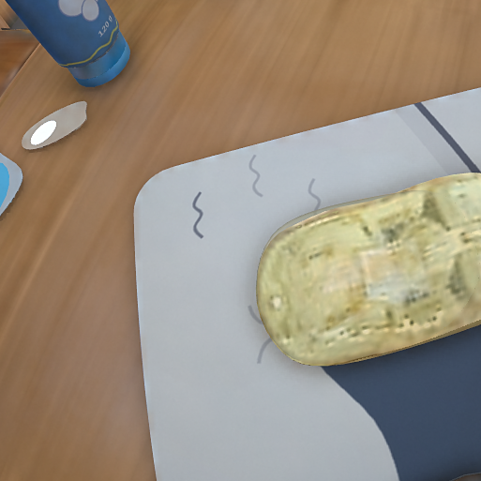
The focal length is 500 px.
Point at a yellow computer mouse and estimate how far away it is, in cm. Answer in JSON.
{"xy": [416, 280], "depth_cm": 15.8}
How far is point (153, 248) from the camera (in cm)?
21.0
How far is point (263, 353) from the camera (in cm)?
18.0
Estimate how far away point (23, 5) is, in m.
0.21
